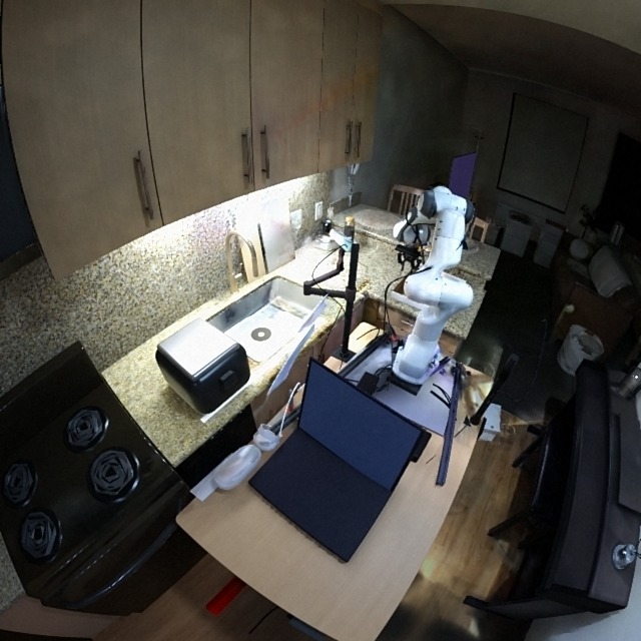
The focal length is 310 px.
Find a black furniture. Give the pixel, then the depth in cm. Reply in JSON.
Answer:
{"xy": [541, 510], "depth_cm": 99.7}

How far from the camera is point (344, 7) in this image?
0.93 metres

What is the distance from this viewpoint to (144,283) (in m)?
1.19

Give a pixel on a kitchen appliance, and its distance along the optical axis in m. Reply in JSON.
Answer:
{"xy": [206, 382], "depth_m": 0.926}

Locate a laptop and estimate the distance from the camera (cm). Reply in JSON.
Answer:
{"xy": [334, 481], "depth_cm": 89.5}

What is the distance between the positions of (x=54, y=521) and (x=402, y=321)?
1.76 meters

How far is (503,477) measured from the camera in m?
1.61

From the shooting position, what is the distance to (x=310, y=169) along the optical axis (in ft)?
4.34

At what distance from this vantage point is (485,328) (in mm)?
2770

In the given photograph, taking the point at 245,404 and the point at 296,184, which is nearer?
the point at 245,404

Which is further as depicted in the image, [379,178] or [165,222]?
[379,178]

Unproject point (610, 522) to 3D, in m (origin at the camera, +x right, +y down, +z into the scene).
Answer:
(1.126, 0.784, 0.651)

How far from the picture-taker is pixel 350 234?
1.91 meters

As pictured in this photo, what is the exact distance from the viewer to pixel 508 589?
1044 millimetres

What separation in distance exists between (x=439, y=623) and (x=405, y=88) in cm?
389.8

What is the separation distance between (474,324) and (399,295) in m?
1.66

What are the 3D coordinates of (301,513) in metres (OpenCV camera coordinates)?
(-0.055, 0.573, 0.809)

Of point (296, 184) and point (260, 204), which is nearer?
point (260, 204)

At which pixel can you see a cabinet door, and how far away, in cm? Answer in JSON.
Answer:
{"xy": [201, 114], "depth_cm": 77.8}

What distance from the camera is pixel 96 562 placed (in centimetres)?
58.7

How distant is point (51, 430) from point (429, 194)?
67.47 inches
